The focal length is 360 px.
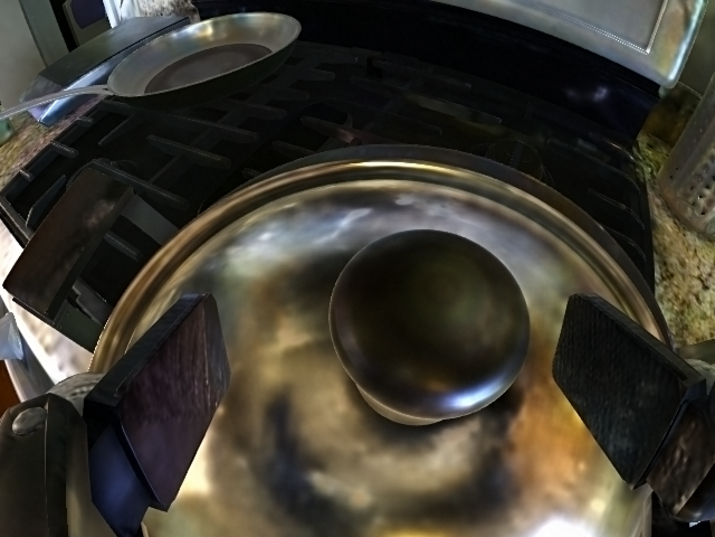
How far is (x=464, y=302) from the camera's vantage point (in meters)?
0.06

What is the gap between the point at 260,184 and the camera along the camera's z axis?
0.610 ft

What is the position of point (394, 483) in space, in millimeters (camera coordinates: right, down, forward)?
(9, 50, 74)

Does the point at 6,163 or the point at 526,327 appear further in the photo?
the point at 6,163

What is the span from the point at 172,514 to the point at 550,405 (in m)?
0.11

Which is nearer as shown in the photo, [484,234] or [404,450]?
[404,450]

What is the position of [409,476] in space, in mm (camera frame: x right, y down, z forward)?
(12, 49, 75)

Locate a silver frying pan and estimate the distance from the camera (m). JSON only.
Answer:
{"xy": [201, 64], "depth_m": 0.431}

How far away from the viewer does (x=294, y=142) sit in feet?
1.18

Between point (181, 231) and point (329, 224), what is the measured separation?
8.8cm

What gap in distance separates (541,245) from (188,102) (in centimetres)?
37.2

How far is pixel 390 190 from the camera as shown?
150mm

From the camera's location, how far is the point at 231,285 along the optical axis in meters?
0.11

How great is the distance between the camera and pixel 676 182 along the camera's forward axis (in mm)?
306

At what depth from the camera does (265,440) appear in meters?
0.08

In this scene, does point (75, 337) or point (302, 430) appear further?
point (75, 337)

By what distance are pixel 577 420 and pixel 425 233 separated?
6.9 cm

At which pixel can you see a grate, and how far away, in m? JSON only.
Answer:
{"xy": [322, 54], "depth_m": 0.438}

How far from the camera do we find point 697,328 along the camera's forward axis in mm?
239
